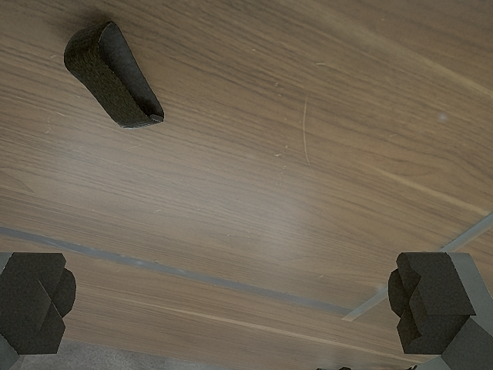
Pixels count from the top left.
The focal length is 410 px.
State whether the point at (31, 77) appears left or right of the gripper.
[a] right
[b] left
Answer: b
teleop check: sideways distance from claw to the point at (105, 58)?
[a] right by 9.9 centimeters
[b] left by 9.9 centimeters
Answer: b
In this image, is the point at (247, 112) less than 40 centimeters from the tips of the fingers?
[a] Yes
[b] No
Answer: a
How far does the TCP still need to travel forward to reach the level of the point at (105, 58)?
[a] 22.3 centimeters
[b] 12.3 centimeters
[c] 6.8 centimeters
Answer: a
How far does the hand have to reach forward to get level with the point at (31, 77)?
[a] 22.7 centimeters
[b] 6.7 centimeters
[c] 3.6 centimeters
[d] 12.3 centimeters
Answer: a
